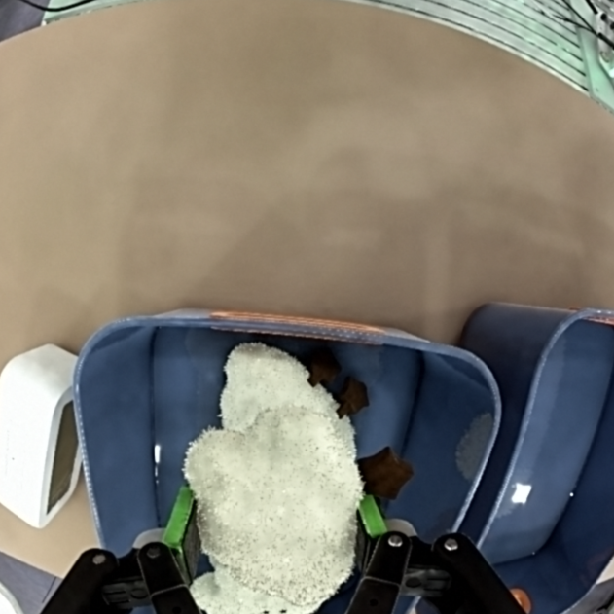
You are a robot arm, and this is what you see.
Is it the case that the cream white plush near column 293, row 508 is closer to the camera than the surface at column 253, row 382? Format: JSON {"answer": true}
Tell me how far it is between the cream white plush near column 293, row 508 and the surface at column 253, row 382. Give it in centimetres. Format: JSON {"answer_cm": 9.2}
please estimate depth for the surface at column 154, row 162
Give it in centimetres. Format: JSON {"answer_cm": 20.7}
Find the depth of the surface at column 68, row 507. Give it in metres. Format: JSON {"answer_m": 0.233}
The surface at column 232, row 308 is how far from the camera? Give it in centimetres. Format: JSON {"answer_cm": 22.3}
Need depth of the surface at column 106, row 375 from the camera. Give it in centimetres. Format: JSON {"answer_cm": 15.5}
